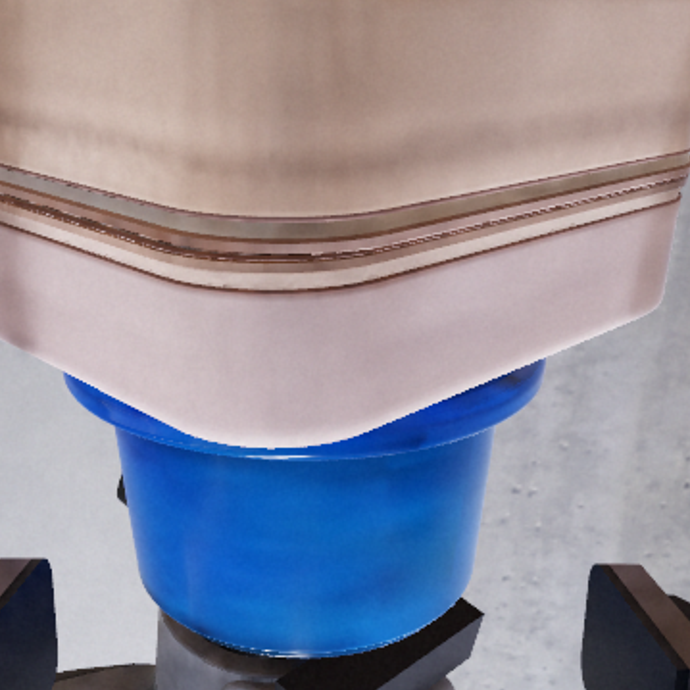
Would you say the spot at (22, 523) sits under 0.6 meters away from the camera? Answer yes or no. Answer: no
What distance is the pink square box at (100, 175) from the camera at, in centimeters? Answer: That's 10.4 centimeters.
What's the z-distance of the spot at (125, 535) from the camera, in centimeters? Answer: It's roughly 83.2 centimeters from the lens.
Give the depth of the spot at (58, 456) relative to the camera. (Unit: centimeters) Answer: Around 79.9 centimeters.
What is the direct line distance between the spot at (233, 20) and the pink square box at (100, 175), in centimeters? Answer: Around 2.6 centimeters, point to point.
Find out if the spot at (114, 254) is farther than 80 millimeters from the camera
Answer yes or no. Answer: yes
